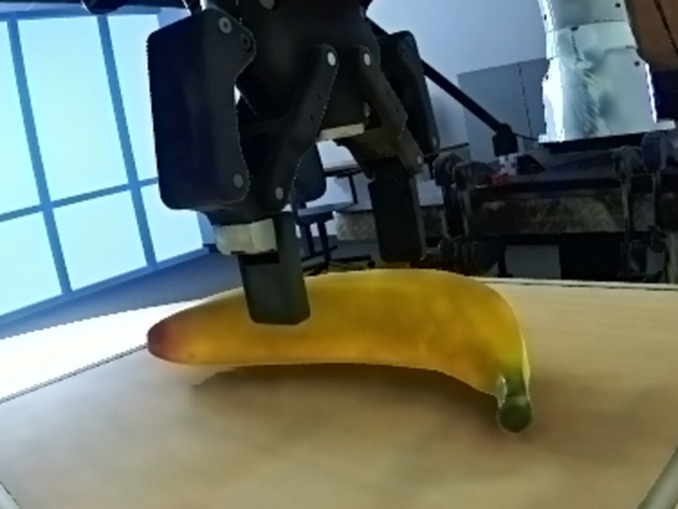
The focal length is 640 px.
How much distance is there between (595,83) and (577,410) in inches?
24.51

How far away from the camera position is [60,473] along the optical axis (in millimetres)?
202

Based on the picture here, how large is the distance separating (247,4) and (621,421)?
17.9 centimetres

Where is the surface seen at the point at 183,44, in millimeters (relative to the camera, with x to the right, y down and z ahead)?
(-46, -63, 180)

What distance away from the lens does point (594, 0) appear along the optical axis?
0.685 meters

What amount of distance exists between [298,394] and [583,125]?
0.603m

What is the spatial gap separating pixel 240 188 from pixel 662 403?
0.473 ft

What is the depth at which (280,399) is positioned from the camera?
0.791ft

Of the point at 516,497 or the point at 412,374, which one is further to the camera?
the point at 412,374

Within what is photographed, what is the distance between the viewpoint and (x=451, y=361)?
0.688 ft

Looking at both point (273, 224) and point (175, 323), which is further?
point (175, 323)

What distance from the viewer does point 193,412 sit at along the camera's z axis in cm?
24.2

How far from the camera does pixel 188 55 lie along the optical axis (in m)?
0.179

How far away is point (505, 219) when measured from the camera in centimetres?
67.5

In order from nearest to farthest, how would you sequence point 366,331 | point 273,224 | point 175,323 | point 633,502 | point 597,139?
point 633,502
point 273,224
point 366,331
point 175,323
point 597,139

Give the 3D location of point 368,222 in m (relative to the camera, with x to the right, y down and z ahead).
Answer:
(0.037, -0.039, 0.795)

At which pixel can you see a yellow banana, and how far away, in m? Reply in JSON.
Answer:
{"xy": [453, 329], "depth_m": 0.209}

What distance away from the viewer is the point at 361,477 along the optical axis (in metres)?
0.173
